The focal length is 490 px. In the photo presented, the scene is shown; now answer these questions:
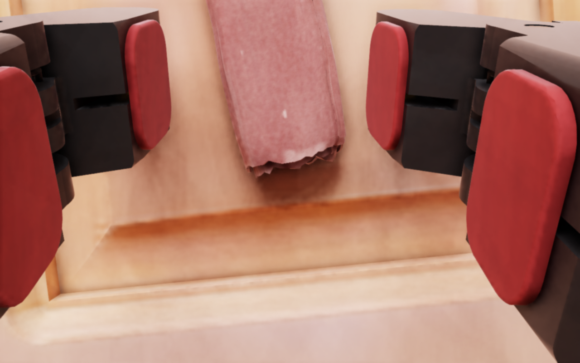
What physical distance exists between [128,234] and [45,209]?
0.341ft

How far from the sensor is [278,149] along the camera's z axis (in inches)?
6.34

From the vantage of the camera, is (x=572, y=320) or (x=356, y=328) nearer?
(x=572, y=320)

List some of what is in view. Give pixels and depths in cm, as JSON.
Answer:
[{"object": "red sanding block", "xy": [282, 58], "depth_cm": 15.9}]

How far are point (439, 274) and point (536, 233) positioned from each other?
4.78 inches

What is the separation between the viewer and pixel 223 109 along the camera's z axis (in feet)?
0.596

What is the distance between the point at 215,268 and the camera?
0.191 meters

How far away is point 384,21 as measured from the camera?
145 millimetres

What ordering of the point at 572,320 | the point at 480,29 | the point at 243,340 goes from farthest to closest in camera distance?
the point at 243,340 → the point at 480,29 → the point at 572,320

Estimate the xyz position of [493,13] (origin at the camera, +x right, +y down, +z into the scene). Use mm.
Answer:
(77, -63, 186)

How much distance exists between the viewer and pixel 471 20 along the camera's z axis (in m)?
0.131

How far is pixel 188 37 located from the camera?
0.590ft

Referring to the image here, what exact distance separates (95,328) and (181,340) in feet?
0.104

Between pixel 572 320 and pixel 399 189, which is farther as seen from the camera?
pixel 399 189

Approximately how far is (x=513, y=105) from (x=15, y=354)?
0.182 m

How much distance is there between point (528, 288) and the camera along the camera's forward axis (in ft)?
0.231

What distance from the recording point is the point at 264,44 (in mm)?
159

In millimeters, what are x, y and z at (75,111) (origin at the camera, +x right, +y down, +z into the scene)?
(-53, -17, 122)
